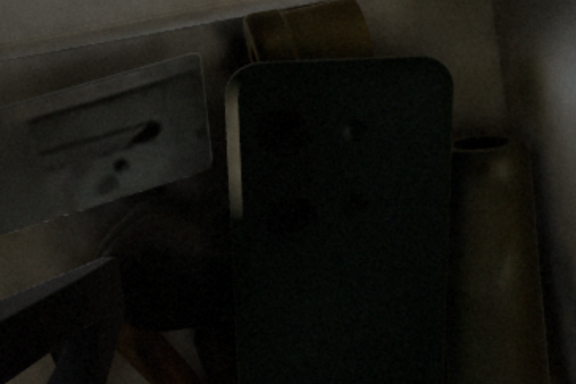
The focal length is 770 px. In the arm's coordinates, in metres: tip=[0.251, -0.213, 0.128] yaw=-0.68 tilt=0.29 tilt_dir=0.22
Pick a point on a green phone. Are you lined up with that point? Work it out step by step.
Green phone: at (329, 197)
Going straight down, the gripper lands at: (303, 154)
Error right in the picture ≈ 0.010 m
Error up in the picture ≈ -0.017 m
Picture right, in the arm's axes = (cos(yaw), sin(yaw)) = (cos(-0.68), sin(-0.68)) = (0.778, -0.629)
Picture up, in the arm's axes = (-sin(yaw), cos(yaw)) = (0.629, 0.778)
Move = error right · picture right + error up · picture up = 0.010 · (0.778, -0.629) + (-0.017) · (0.629, 0.778) = (-0.003, -0.020) m
Target = tip + move = (0.251, -0.213) + (-0.003, -0.020) = (0.248, -0.233) m
Length of the move = √((-0.003)² + (-0.020)²) = 0.02022 m
Lined up (within 0.02 m)? 0.02022 ≥ 0.02, so no
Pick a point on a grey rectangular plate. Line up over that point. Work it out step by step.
Grey rectangular plate: at (96, 121)
Going straight down, the gripper lands at: (303, 154)
Error right in the picture ≈ -0.077 m
Error up in the picture ≈ 0.009 m
Picture right, in the arm's axes = (cos(yaw), sin(yaw)) = (cos(-0.68), sin(-0.68)) = (0.778, -0.629)
Picture up, in the arm's axes = (-sin(yaw), cos(yaw)) = (0.629, 0.778)
Move = error right · picture right + error up · picture up = -0.077 · (0.778, -0.629) + 0.009 · (0.629, 0.778) = (-0.054, 0.055) m
Target = tip + move = (0.251, -0.213) + (-0.054, 0.055) = (0.197, -0.158) m
Length of the move = √((-0.054)² + 0.055²) = 0.077 m
Lined up already (within 0.02 m)? 0.077 ≥ 0.02, so no
